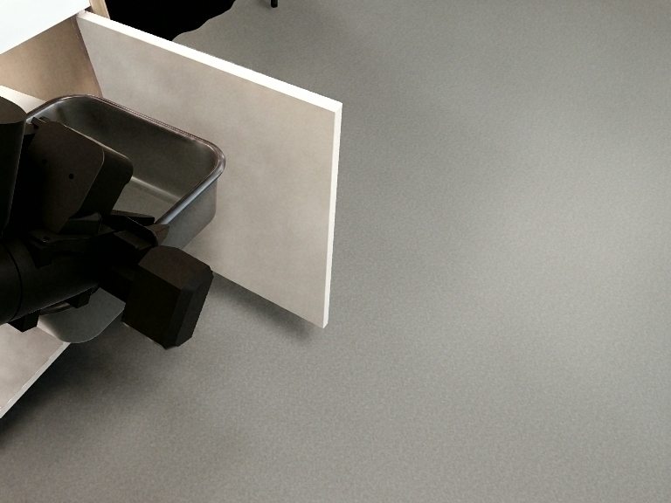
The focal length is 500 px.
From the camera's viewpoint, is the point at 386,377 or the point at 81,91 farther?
the point at 386,377

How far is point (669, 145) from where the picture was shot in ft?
4.10

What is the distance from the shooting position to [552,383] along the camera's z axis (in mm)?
813

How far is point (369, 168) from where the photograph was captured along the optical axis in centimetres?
113.9

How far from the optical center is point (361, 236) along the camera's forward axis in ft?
3.29

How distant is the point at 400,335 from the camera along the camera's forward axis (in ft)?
2.82

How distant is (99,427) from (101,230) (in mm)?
544

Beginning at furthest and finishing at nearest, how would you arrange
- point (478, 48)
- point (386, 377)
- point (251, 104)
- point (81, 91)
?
point (478, 48) > point (386, 377) > point (81, 91) > point (251, 104)

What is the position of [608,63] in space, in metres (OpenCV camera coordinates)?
(0.823, -0.568, 1.503)

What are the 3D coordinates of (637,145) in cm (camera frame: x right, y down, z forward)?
(75.3, -26.5, 124.3)

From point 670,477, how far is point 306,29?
144.1 centimetres

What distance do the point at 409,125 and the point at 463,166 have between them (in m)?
0.19

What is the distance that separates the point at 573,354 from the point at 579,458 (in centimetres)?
17.8

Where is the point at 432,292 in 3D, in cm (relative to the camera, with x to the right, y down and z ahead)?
(18.0, 7.7, 92.1)

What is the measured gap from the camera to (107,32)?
51.2cm

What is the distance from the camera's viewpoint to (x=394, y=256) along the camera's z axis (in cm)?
97.4

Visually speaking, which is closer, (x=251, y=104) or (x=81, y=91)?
(x=251, y=104)

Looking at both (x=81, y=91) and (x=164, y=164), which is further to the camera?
(x=81, y=91)

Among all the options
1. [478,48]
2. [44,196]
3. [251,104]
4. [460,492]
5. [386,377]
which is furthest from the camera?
[478,48]

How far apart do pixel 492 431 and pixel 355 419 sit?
209 mm

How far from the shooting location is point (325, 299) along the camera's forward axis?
0.65 metres

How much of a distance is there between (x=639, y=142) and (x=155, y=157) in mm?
1206

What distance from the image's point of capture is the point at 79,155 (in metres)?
0.29
